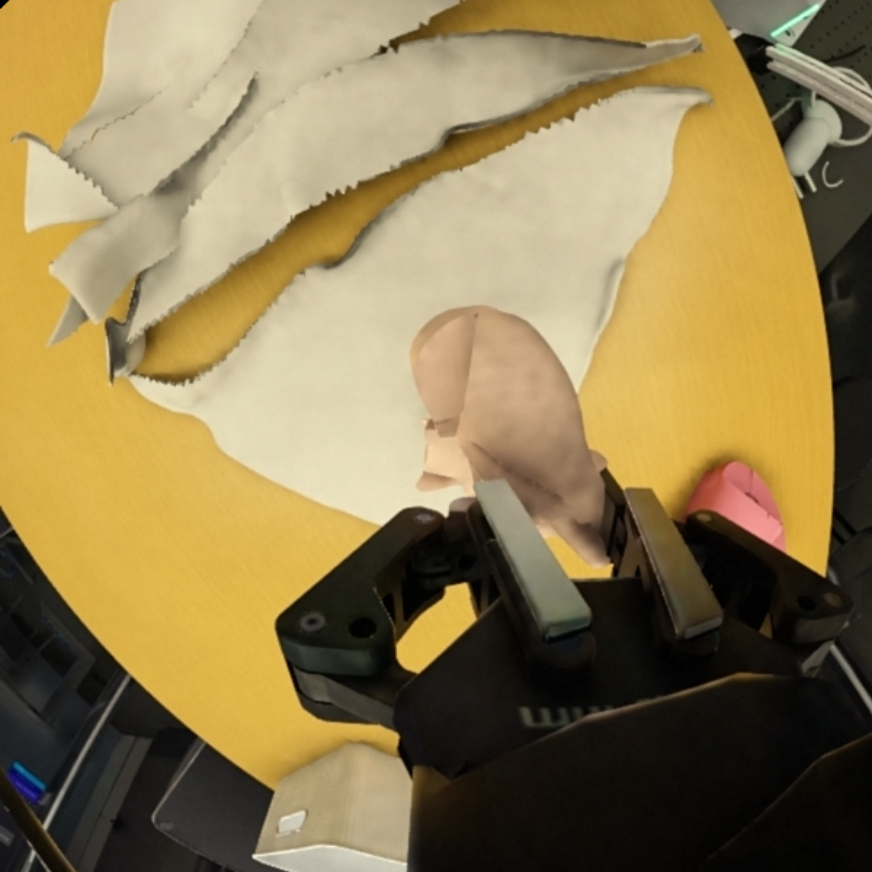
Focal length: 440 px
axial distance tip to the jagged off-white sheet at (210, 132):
10.8 centimeters
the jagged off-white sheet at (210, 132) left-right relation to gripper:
left
